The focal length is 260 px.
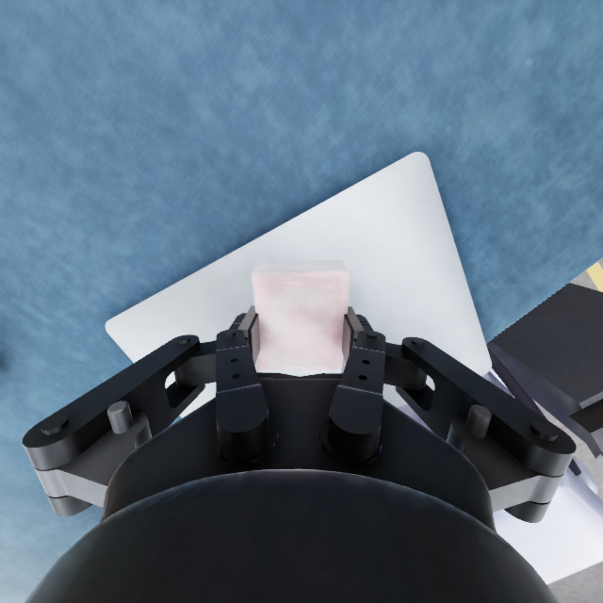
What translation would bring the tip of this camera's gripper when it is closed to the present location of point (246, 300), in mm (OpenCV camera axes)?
(-47, -15, 64)

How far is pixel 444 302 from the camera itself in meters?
0.219

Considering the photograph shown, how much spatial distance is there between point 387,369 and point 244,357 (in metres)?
0.062

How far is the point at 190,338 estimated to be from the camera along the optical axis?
0.110 meters

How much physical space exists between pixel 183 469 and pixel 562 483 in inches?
16.37

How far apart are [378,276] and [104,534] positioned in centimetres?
20.7

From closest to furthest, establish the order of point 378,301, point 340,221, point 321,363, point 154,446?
point 154,446 < point 321,363 < point 340,221 < point 378,301

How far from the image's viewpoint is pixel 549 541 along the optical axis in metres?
0.308

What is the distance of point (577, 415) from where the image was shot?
27.7cm

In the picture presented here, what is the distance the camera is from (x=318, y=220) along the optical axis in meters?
0.197

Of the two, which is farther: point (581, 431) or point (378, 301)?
point (581, 431)

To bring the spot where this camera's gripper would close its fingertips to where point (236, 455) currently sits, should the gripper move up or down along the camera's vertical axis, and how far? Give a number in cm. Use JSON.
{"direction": "down", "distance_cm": 2.1}

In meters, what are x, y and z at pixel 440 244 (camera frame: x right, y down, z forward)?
(0.110, -0.045, 0.203)

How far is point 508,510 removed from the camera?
68 mm

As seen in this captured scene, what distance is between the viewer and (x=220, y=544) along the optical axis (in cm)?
2.2

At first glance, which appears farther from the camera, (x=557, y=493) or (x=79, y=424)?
(x=557, y=493)

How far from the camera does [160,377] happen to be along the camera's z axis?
8.9cm

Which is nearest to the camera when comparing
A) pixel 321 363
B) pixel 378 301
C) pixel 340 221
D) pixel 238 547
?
pixel 238 547

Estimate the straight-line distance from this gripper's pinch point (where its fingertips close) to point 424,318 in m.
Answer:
0.128

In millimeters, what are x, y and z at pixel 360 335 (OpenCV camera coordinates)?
(26, 15, 114)

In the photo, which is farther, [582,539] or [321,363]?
[582,539]

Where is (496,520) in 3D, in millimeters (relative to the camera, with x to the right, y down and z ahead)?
(227, 255, 297)

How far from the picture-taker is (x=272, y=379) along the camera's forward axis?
0.086 metres

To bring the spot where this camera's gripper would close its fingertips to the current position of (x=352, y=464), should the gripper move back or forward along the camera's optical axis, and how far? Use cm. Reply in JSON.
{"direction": "back", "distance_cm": 9.9}

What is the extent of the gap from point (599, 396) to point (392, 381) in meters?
0.329

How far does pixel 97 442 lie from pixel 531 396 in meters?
0.577
